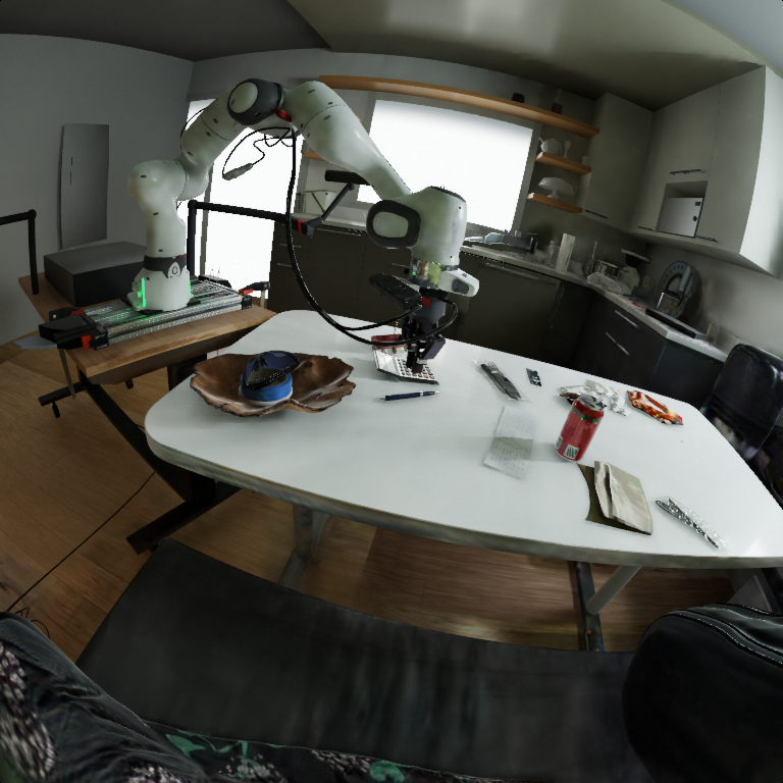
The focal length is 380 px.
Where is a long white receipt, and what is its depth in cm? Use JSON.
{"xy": [517, 458], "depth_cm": 66.1}
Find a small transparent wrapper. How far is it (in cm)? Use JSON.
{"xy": [667, 507], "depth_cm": 56.9}
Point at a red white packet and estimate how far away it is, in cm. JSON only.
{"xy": [668, 415], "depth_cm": 92.9}
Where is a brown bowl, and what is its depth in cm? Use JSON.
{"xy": [305, 384], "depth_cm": 72.7}
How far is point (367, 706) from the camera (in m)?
0.415
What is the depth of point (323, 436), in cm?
62.8
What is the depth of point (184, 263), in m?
0.854
